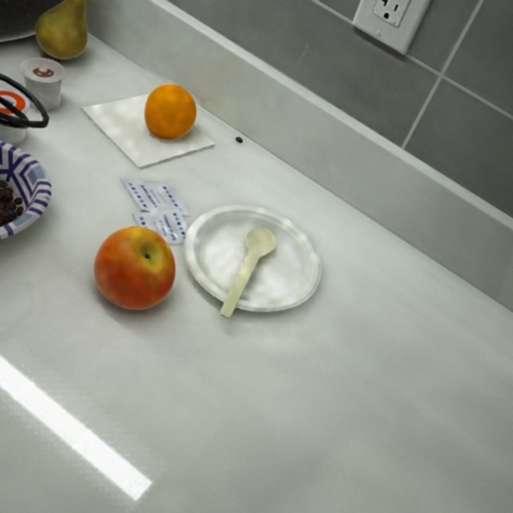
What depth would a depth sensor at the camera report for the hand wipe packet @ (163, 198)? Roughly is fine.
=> roughly 0.67 m
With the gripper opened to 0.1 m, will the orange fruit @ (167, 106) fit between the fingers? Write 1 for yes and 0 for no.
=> 1
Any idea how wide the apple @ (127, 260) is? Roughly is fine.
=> roughly 0.07 m
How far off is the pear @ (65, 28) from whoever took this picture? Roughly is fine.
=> roughly 0.75 m
